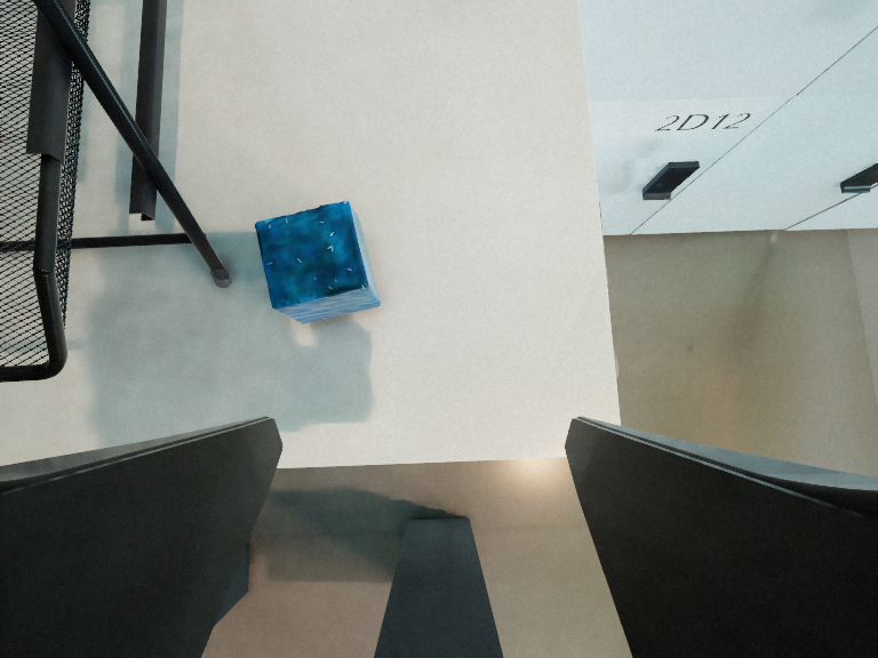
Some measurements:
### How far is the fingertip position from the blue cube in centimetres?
17.1 cm

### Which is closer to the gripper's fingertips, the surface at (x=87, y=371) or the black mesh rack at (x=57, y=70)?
the black mesh rack

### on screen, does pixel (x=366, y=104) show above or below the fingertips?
above

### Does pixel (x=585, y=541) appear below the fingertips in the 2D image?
yes

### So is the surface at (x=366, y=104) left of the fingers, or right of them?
left

